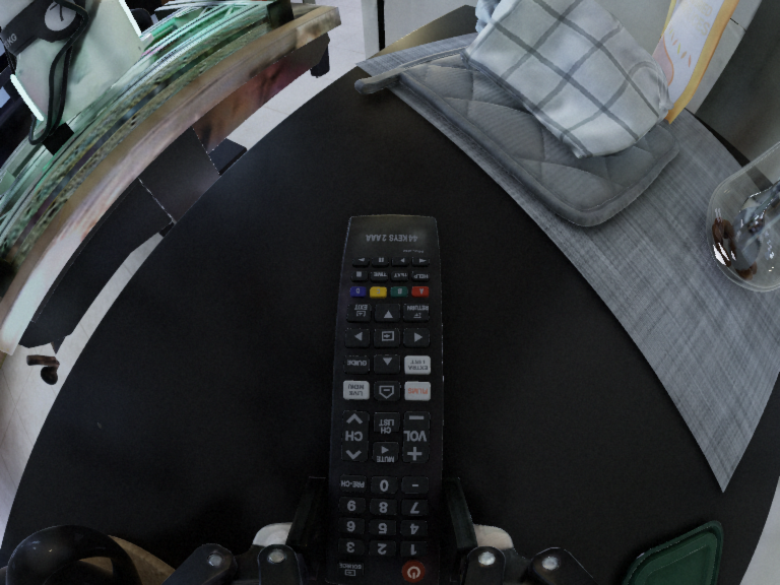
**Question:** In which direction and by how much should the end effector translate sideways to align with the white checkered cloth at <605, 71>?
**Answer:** 6 in to the right

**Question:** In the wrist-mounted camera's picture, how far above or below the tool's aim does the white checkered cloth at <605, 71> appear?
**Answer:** 9 in up

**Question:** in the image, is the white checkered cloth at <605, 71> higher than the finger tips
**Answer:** yes

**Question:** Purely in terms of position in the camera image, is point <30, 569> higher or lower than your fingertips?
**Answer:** lower

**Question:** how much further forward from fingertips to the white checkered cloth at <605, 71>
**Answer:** ~4 in

